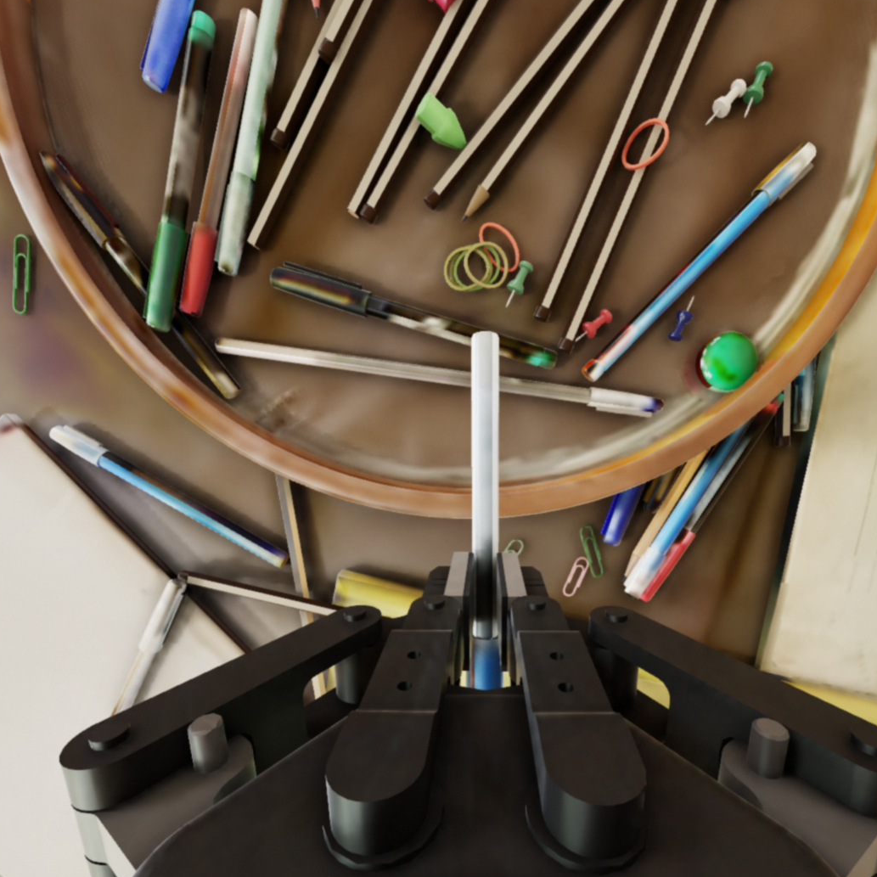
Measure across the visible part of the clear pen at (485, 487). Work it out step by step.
Real size: about 9.8 cm
Endpoints: (485, 331), (485, 638)
Size in pixels = 638 - 331 = 307 px
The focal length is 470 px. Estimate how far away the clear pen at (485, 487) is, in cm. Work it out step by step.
Depth = focal length * real size / size in pixels = 470 * 9.8 / 307 = 15.0 cm
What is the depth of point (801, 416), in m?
0.26
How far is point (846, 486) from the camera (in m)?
0.26
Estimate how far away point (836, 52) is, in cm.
22.4
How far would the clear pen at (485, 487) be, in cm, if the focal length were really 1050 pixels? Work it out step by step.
Depth = focal length * real size / size in pixels = 1050 * 9.8 / 307 = 33.5 cm
